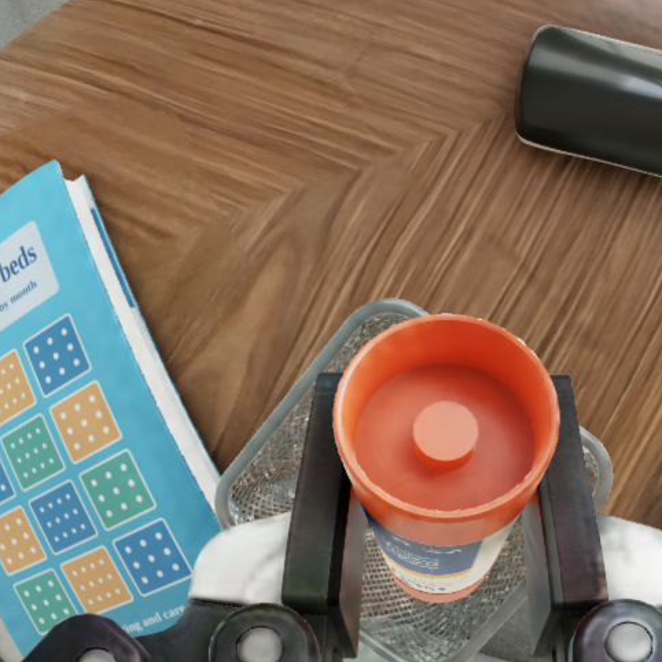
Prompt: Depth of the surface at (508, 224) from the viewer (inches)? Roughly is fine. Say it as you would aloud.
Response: Twelve inches.

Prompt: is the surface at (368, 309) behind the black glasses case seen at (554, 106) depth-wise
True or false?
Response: False.

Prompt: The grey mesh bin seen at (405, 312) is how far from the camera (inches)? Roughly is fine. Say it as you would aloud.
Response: Eight inches.

